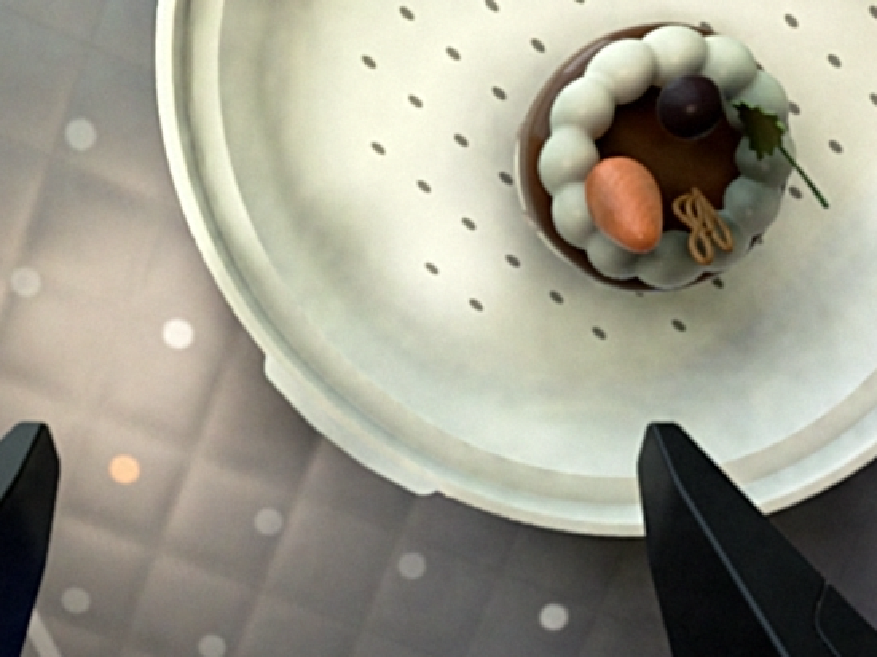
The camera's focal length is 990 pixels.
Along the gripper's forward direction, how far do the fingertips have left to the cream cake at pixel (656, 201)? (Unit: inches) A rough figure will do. Something like 3 in.
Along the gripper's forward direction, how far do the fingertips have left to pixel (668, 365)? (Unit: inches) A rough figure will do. Something like 5 in.
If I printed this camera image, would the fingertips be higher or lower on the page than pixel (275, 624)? In the camera image, the fingertips appear higher than pixel (275, 624).
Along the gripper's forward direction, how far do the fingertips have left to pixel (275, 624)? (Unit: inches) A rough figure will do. Something like 3 in.
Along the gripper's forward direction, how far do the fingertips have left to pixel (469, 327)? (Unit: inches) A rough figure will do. Something like 5 in.
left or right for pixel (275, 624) Pretty sure it's left.
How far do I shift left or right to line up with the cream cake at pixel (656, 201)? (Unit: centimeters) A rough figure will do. Close to 7 cm right.
